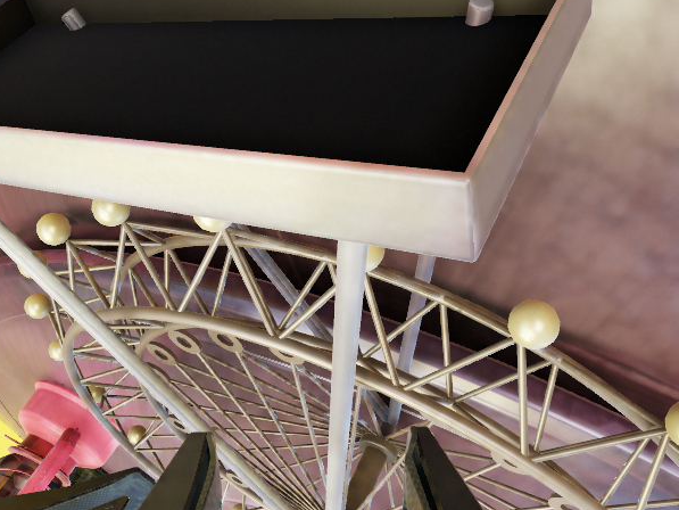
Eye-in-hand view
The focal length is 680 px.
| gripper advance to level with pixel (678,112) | 132 mm |
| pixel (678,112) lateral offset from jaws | right: 122 mm |
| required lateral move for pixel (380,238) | right |
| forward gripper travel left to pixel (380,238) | 24 mm |
